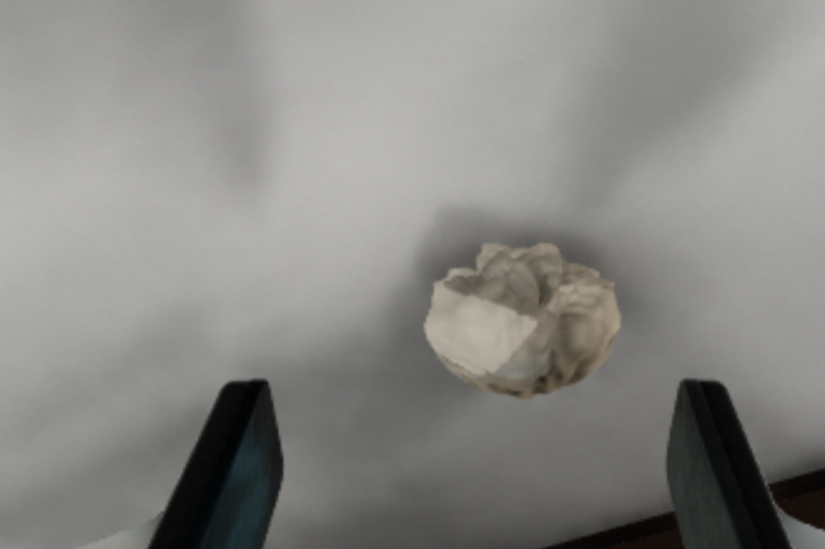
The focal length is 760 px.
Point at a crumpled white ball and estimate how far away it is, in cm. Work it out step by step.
Position in the image: (537, 304)
Edge pixels: (446, 276), (598, 365)
Apparent size = √((598 - 446)² + (365 - 276)²) = 176 px
Real size ≈ 3.7 cm
Distance = focal length · real size / apparent size = 760 · 3.7 / 176 = 16.0 cm
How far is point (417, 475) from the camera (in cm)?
25.3
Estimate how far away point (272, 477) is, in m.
0.120
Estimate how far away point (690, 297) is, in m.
0.182
